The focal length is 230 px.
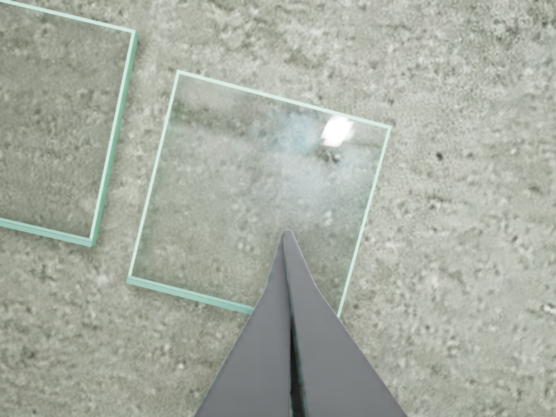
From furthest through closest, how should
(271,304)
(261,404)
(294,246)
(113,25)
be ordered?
(113,25), (294,246), (271,304), (261,404)

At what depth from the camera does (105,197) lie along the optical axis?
0.361ft

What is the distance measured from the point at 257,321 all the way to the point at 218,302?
0.06m

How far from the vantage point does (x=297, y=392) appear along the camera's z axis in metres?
0.08

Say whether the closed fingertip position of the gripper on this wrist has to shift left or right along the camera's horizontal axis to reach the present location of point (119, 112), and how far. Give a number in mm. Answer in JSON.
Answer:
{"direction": "left", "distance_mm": 75}

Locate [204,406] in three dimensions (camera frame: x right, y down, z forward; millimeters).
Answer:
(-13, 36, 42)

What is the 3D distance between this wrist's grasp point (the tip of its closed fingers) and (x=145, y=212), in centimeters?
6.6

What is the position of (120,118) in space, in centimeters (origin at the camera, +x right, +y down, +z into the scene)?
(-7.3, -4.1, 10.8)

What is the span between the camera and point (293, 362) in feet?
0.27

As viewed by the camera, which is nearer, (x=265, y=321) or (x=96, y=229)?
(x=265, y=321)

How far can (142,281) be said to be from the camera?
0.11 meters

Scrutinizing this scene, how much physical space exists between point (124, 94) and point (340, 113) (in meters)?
0.10

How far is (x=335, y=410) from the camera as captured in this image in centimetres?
4.0

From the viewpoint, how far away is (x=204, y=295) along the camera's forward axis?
0.357 ft

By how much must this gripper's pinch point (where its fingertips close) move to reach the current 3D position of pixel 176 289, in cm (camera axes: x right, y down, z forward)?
(-5.1, 2.4, 0.6)

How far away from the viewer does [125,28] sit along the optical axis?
105mm

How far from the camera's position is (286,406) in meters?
0.04

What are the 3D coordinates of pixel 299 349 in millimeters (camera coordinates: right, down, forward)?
(4, 30, 49)

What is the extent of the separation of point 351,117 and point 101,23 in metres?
0.12

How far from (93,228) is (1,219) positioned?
0.04 metres

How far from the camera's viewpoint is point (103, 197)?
0.11m

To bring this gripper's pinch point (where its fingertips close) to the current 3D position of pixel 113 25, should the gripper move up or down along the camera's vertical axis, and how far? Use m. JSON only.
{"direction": "up", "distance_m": 0.096}

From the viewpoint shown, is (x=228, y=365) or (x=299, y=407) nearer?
(x=228, y=365)

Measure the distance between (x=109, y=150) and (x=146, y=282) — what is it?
6.3 cm

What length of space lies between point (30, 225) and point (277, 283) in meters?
0.12

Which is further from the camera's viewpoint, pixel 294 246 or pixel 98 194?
pixel 98 194

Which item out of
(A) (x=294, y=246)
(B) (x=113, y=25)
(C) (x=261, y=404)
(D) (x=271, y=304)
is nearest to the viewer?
(C) (x=261, y=404)
